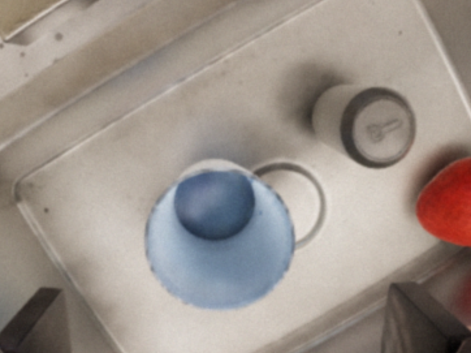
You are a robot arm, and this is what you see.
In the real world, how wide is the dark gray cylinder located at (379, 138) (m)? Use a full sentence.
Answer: To grasp the dark gray cylinder located at (379, 138), the gripper must open about 0.027 m.
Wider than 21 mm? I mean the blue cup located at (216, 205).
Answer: yep
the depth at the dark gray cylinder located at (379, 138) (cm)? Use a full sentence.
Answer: The dark gray cylinder located at (379, 138) appears at a camera distance of 16.7 cm.
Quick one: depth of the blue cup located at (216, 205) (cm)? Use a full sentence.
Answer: Relative to the camera, the blue cup located at (216, 205) sits at a depth of 22.2 cm.
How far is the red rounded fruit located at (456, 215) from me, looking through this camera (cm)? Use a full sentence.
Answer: In camera coordinates, the red rounded fruit located at (456, 215) has a depth of 19.3 cm.
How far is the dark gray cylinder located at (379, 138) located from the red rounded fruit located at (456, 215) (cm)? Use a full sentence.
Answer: A string stretched from the dark gray cylinder located at (379, 138) to the red rounded fruit located at (456, 215) would measure 6.1 cm.
